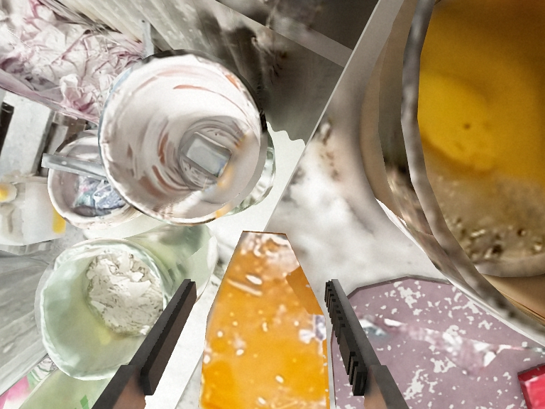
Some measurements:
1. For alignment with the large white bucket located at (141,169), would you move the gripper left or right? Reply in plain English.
With respect to the fingers, the large white bucket located at (141,169) is located on the left.
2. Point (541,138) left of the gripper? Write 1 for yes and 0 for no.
0
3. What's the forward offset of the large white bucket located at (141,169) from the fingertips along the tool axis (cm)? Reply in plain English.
The axial distance from the jaws to the large white bucket located at (141,169) is 33.4 cm.
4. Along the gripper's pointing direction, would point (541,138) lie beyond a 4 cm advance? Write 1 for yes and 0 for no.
0
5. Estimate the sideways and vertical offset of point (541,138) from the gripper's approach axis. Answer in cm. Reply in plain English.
To line the gripper up with point (541,138) in its own frame, it should move 15.3 cm to the right and 8.3 cm up.
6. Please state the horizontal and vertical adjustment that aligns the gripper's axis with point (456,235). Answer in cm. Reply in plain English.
To center point (456,235) on the tool axis, the gripper moves 11.0 cm to the right and 3.1 cm up.
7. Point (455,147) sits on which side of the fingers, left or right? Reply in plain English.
Relative to the gripper, point (455,147) is on the right.
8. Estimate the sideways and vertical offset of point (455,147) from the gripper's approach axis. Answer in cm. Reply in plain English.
To center point (455,147) on the tool axis, the gripper moves 10.7 cm to the right and 7.8 cm up.
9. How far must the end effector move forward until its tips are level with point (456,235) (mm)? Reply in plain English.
Along the tool axis, point (456,235) sits beyond the tool tip by 7 mm.
